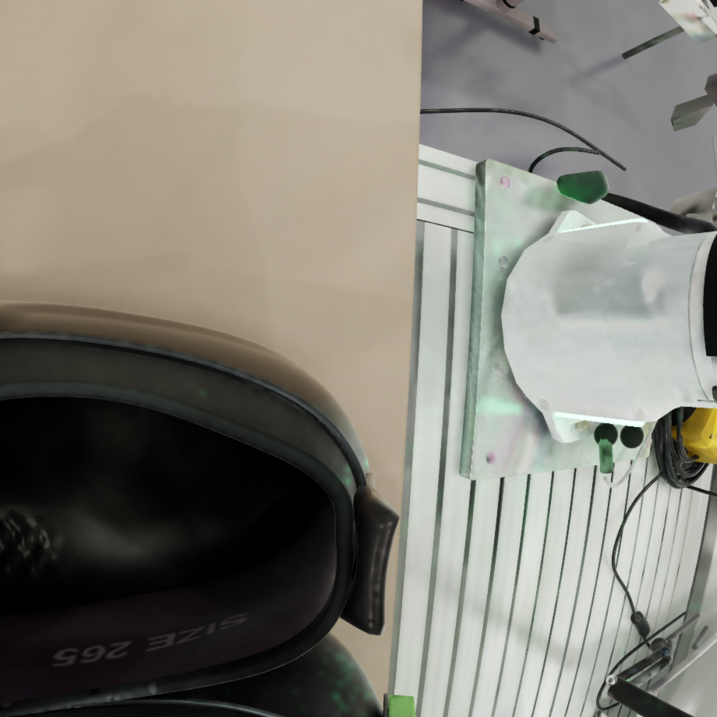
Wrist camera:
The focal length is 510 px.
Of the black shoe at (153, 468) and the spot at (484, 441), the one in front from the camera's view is the black shoe at (153, 468).
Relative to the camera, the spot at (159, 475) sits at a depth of 4.9 inches.
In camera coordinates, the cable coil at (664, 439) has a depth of 17.9 inches.
